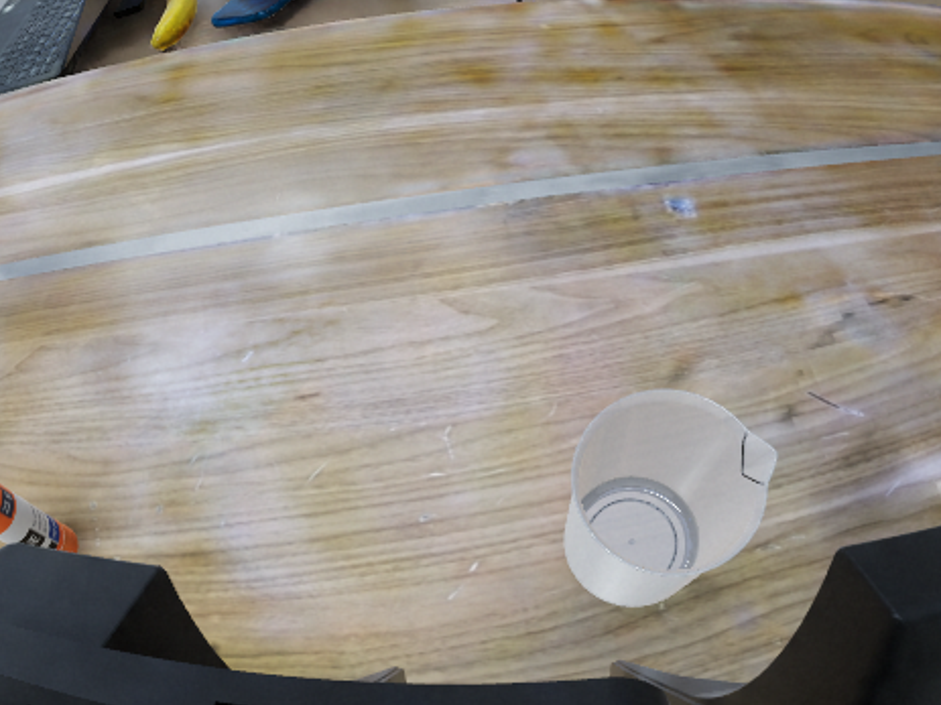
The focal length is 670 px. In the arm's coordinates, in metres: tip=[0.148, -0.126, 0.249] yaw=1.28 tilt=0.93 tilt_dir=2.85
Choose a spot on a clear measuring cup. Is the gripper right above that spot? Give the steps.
Clear measuring cup: at (643, 523)
Going straight down, the gripper lands at: (508, 697)
Offset right in the picture ≈ 0.070 m
Offset up in the picture ≈ 0.084 m
Picture right, in the arm's axes = (cos(yaw), sin(yaw)) = (cos(1.28), sin(1.28)) = (0.287, 0.958)
Picture up, in the arm's axes = (-sin(yaw), cos(yaw)) = (-0.958, 0.287)
Move = offset right * picture right + offset up * picture up = 0.070 * (0.287, 0.958) + 0.084 * (-0.958, 0.287) = (-0.060, 0.091) m
Target = tip + move = (0.148, -0.126) + (-0.060, 0.091) = (0.088, -0.035) m
Length of the move = sqrt((-0.060)^2 + 0.091^2) = 0.109 m
Lined up (within 0.02 m)? 0.109 >= 0.02, so no
